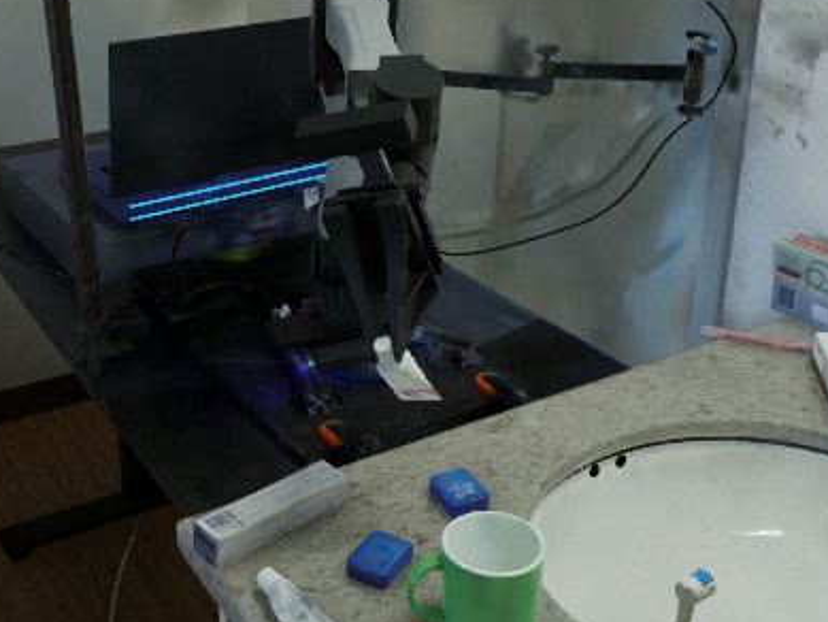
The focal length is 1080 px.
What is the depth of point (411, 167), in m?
0.89
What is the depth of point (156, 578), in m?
2.18
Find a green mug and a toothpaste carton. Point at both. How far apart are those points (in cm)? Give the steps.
Green mug: at (492, 559), depth ≈ 84.5 cm
Toothpaste carton: at (316, 495), depth ≈ 96.1 cm
Gap in the image plane ≈ 14.2 cm
Depth gap = 96.1 - 84.5 = 11.6 cm
Straight-line distance = √(gap in the image plane² + depth gap²) = √(14.2² + 11.6²) = 18.3 cm
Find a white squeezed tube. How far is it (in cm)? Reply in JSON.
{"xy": [294, 614], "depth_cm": 83.2}
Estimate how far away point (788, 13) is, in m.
1.38
